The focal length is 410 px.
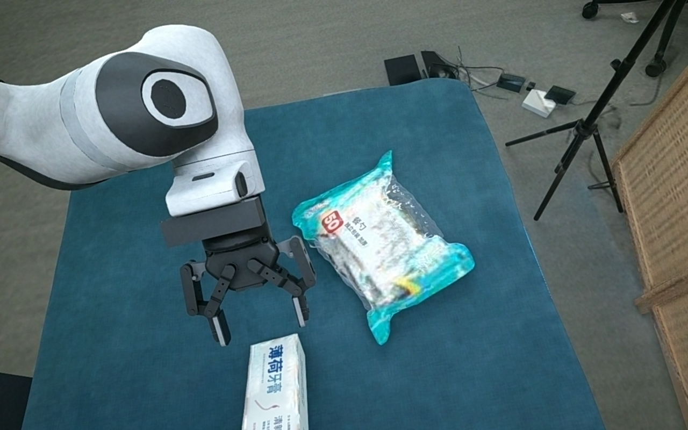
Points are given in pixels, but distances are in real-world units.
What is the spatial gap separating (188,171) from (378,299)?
27.2 cm

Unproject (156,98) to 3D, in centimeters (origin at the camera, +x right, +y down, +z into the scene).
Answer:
(-15.0, -9.3, 32.6)

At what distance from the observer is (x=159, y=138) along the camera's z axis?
331 millimetres

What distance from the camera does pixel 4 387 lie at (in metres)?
0.605

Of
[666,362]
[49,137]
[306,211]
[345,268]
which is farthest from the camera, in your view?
[666,362]

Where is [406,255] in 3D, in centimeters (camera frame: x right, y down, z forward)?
(8.1, 5.3, 53.0)

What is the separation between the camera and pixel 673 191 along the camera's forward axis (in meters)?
1.095

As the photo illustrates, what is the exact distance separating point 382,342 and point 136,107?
0.371 m

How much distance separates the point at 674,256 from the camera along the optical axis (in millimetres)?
1081

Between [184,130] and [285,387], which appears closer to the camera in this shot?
[184,130]

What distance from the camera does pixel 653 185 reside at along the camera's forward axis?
1180 millimetres

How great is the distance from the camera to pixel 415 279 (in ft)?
1.734

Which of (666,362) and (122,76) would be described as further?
(666,362)

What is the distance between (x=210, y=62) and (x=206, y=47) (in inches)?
0.60

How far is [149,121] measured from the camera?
0.320 meters

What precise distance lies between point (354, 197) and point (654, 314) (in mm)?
1066

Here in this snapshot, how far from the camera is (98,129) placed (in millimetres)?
314
